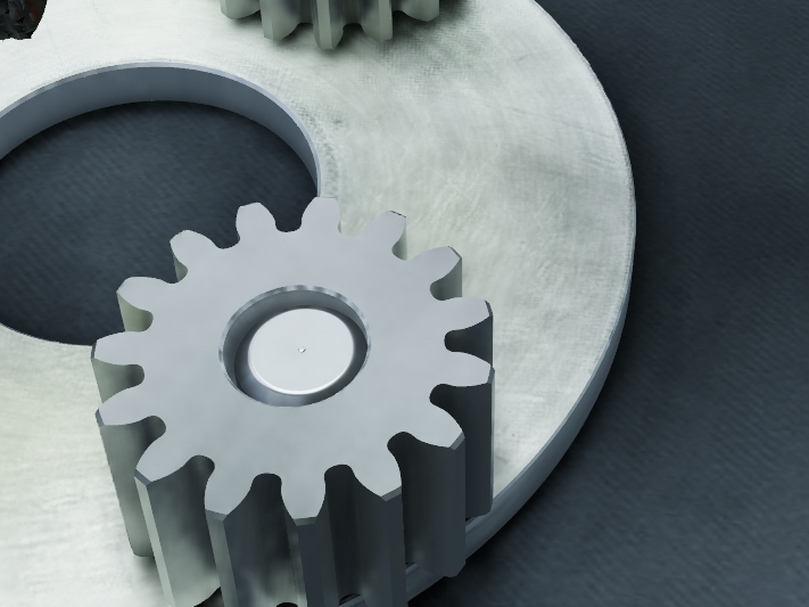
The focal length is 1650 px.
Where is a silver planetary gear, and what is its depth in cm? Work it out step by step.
Location: (349, 506)
Opposite edges: (102, 402), (494, 402)
Span in the image = 494 - 102 = 392 px
Actual span ≈ 4.0 cm
Distance = focal length × actual span / span in the image = 1650 × 4.0 / 392 = 16.8 cm
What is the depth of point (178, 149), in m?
0.241
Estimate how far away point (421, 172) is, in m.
0.228
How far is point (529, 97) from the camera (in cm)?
24.0
